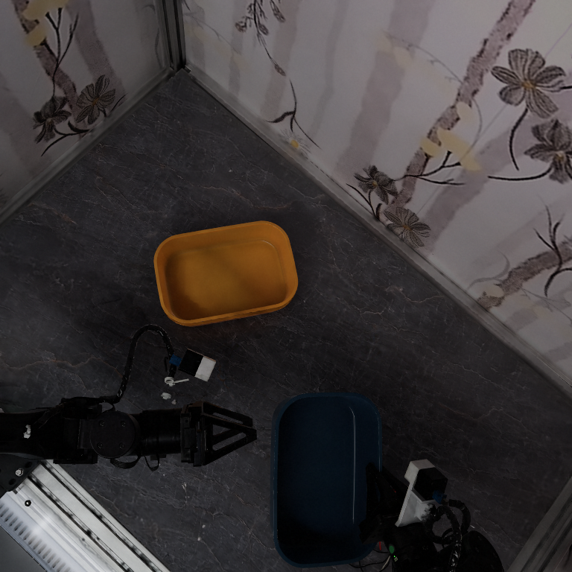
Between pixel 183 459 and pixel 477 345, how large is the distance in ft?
2.103

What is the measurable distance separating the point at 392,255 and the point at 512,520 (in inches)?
21.13

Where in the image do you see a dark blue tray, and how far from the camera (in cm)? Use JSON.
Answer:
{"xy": [333, 480], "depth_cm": 94.6}

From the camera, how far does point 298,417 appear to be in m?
0.936

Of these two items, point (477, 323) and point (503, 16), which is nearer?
point (503, 16)

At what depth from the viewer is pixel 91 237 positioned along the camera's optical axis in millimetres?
1168

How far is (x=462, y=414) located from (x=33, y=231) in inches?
34.67

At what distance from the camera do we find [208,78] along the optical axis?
1.301 metres

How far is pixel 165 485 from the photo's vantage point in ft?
3.496

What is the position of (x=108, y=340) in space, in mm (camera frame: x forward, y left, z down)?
(1120, 325, 100)

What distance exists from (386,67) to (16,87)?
601 millimetres

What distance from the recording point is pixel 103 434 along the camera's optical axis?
2.492 feet

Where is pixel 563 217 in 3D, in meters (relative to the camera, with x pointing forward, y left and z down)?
(0.898, -0.407, -0.100)

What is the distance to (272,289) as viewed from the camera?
114.7 cm

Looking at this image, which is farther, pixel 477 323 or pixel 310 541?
pixel 477 323

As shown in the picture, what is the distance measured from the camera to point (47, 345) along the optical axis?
3.632 feet

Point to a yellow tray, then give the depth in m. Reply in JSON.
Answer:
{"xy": [211, 268], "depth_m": 1.145}

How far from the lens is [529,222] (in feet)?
3.147
